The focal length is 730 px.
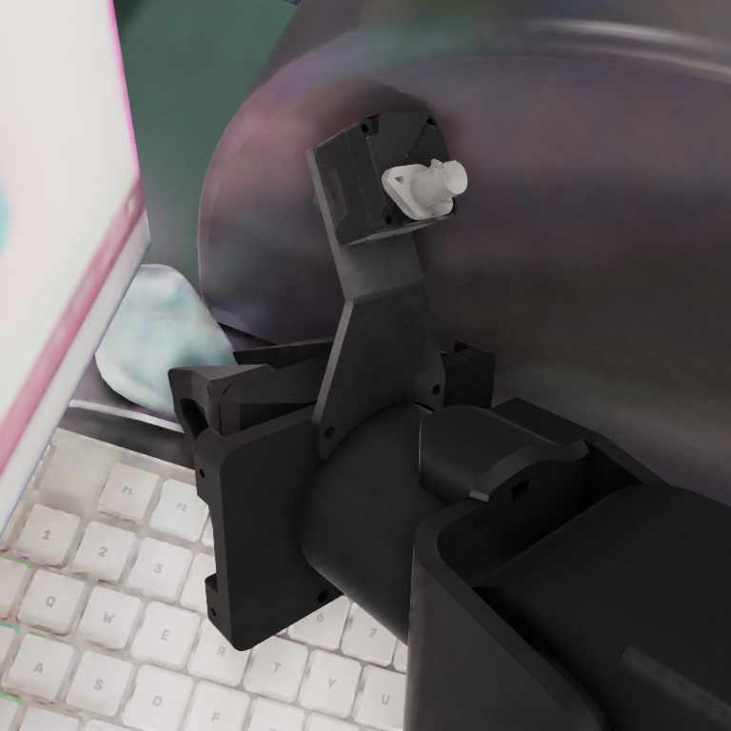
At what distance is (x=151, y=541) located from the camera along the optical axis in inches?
9.65

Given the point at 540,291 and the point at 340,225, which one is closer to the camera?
the point at 340,225

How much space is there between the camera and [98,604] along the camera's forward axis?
0.23 metres

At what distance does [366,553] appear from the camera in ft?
0.58

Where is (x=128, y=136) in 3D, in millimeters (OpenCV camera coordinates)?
(-62, -59, 189)

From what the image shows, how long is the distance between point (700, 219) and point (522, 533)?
0.09 meters

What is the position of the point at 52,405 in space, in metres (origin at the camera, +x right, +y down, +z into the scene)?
(-0.082, 0.010, 0.191)

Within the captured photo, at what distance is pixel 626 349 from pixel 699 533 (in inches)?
3.85

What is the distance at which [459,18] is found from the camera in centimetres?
16.3

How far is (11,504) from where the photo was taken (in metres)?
0.18

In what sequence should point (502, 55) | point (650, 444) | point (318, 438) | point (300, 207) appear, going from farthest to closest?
point (650, 444) → point (300, 207) → point (318, 438) → point (502, 55)

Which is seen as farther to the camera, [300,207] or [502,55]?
[300,207]

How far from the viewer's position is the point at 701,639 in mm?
126

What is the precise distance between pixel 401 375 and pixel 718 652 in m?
0.10

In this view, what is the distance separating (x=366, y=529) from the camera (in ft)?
0.59

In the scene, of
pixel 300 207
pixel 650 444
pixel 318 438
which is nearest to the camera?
pixel 318 438

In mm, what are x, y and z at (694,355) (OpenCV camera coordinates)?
(105, -3, 233)

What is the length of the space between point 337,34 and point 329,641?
0.612 ft

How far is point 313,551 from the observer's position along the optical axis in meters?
0.20

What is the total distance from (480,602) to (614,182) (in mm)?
108

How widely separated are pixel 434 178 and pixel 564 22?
43mm

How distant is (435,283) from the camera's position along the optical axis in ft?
0.79
